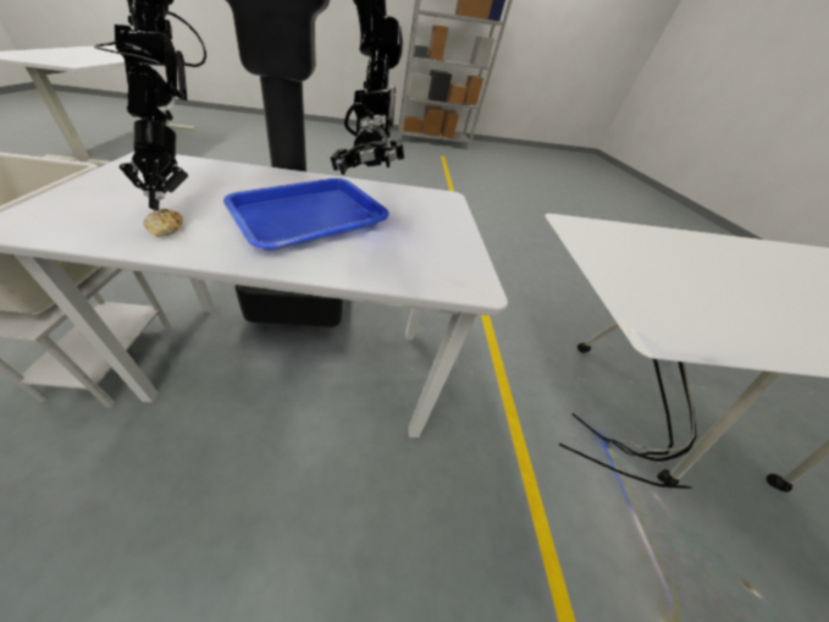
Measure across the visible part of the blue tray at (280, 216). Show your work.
True size ≈ 38.1 cm
Opposite edges: (236, 223), (379, 202)
Size in pixels = √((379 − 236)² + (223 − 202)²) = 145 px
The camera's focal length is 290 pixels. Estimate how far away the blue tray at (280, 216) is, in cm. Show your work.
Distance from the camera = focal length × true size ÷ size in pixels = 290 × 38.1 ÷ 145 = 76.2 cm
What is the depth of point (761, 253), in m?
0.94
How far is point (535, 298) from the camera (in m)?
1.84
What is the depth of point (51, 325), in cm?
84.0
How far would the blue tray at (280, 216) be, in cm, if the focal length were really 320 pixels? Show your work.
Distance from the camera = focal length × true size ÷ size in pixels = 320 × 38.1 ÷ 145 = 84.1 cm
